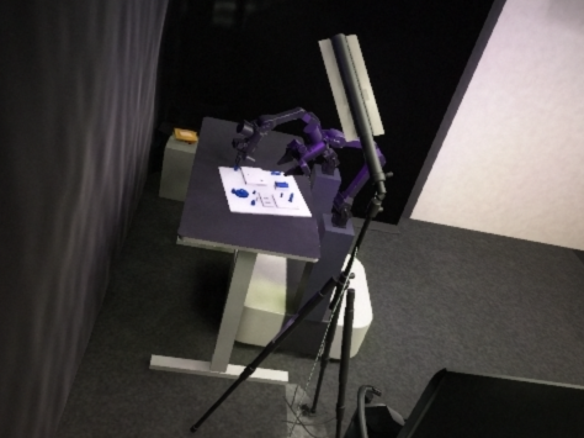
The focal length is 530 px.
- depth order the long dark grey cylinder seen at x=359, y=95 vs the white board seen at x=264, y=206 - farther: The white board.
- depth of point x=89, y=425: 2.27 m.
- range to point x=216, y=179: 2.52 m.
